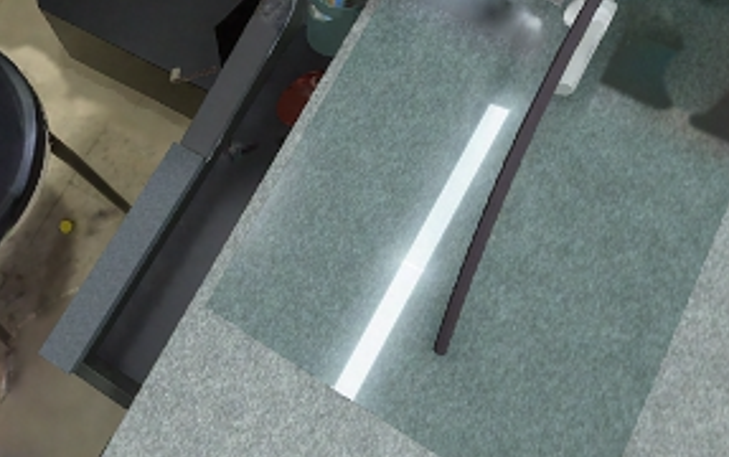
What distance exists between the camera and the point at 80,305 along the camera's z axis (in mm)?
460

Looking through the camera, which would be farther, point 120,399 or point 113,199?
point 113,199

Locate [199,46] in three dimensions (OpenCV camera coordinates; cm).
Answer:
(-30.1, -33.3, 99.3)

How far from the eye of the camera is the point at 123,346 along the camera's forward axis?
55.0cm

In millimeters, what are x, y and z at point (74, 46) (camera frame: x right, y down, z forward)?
(-601, -381, 1067)

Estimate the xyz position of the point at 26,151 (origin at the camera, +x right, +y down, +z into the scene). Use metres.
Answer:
(-0.440, -0.099, 0.661)

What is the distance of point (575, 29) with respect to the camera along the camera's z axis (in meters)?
0.413

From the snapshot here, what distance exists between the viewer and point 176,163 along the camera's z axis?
50.0 centimetres

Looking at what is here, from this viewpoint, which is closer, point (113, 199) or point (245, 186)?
point (245, 186)

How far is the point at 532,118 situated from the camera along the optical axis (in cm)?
39.9

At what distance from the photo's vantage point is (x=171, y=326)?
0.563 m

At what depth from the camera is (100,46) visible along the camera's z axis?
1.003 meters

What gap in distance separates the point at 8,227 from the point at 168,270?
11.16 inches

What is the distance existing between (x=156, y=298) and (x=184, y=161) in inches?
6.16

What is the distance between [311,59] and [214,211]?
206 millimetres

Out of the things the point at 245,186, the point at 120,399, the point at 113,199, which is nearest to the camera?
the point at 120,399

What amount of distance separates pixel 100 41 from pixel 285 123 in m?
0.592

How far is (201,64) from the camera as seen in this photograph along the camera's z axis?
988mm

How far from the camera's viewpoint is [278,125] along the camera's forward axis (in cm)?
62.4

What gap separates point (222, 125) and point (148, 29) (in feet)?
1.978

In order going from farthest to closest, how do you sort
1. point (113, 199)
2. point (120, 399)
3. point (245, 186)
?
point (113, 199), point (245, 186), point (120, 399)

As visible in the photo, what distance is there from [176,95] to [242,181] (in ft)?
1.861

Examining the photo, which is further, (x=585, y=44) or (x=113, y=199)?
(x=113, y=199)
